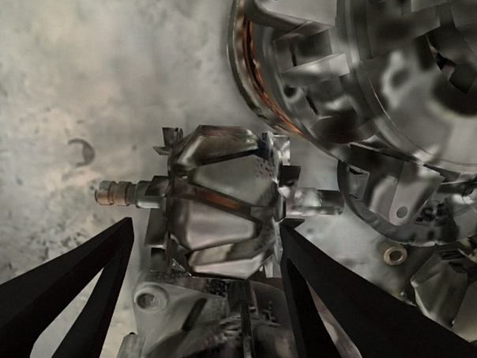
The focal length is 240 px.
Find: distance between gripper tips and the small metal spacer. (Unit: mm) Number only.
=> 165
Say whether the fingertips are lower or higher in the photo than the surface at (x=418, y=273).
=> higher
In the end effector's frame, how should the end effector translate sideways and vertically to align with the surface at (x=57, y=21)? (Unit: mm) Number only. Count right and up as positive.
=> (-103, 95)
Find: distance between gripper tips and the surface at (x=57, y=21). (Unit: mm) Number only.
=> 166
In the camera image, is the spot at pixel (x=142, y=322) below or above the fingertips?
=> below
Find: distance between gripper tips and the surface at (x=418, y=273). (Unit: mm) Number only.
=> 185
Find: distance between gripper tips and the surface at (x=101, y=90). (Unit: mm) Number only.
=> 124
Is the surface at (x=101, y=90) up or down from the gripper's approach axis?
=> up
